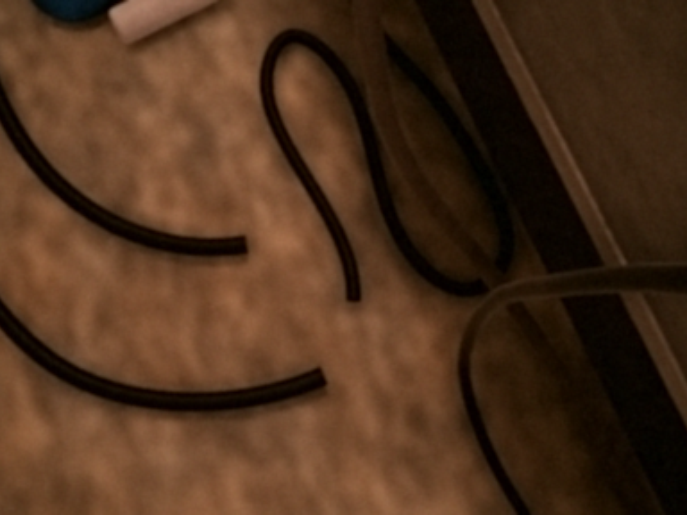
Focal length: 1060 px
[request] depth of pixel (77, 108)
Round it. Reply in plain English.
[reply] I'd say 64 cm.
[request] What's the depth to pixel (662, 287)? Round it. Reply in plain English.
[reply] The depth is 23 cm.
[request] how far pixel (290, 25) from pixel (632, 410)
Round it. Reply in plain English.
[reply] Roughly 31 cm.
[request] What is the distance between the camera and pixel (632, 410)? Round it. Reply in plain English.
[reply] It's 60 cm away.
